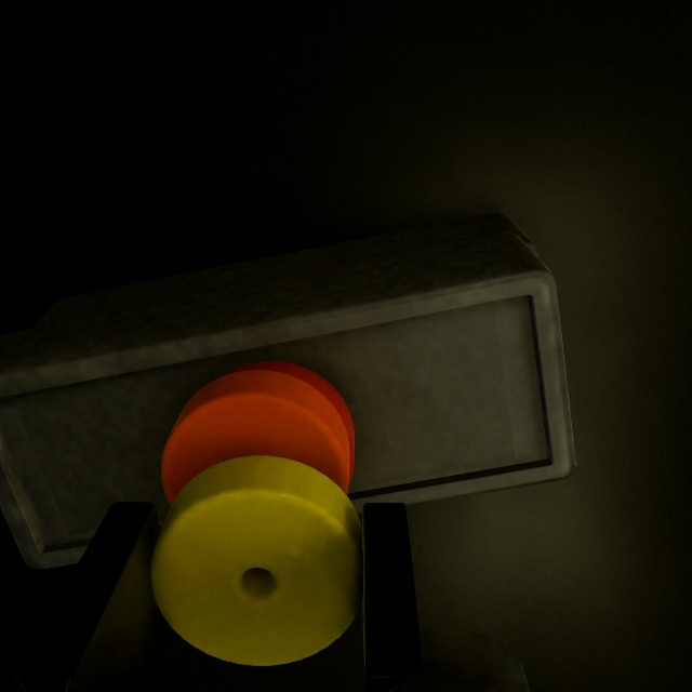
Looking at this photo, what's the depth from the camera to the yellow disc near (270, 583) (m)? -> 0.115m from the camera.
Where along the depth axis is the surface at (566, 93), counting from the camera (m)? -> Roughly 0.181m from the viewpoint.
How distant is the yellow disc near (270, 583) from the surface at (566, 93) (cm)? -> Looks like 13.9cm.
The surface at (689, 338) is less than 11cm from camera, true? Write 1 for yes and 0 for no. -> 0
